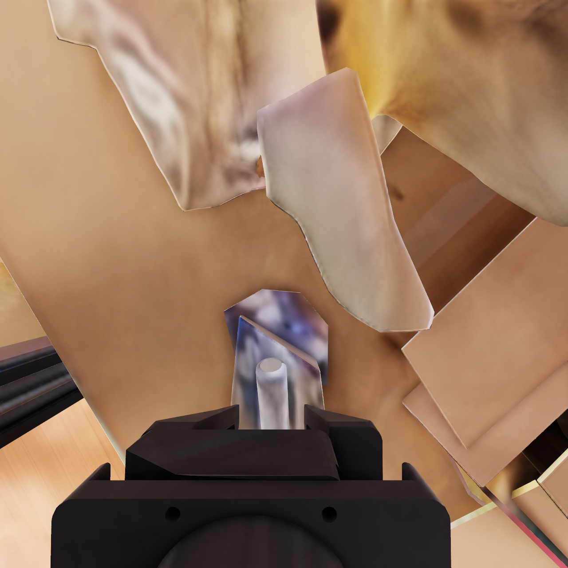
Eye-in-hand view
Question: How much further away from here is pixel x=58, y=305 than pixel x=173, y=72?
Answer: roughly 3.9 cm

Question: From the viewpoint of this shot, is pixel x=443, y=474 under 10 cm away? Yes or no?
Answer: no

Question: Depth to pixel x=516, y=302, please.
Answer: roughly 15.0 cm

